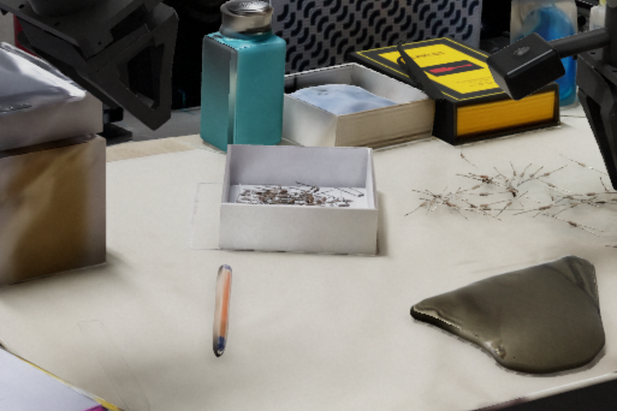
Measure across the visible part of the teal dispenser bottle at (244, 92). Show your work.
Actual size ≈ 6.3 cm
Endpoints: (201, 91), (283, 94)
Size in the image = √((283 − 201)² + (94 − 91)²) = 82 px
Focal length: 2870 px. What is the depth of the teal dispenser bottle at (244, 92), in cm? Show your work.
Distance from the camera = focal length × actual size / size in the image = 2870 × 6.3 / 82 = 220.5 cm
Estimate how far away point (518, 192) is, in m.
2.153
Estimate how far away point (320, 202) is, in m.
2.076
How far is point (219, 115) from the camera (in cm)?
218.9
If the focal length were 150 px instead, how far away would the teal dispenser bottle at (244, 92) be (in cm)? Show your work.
Distance from the camera = focal length × actual size / size in the image = 150 × 6.3 / 82 = 11.5 cm
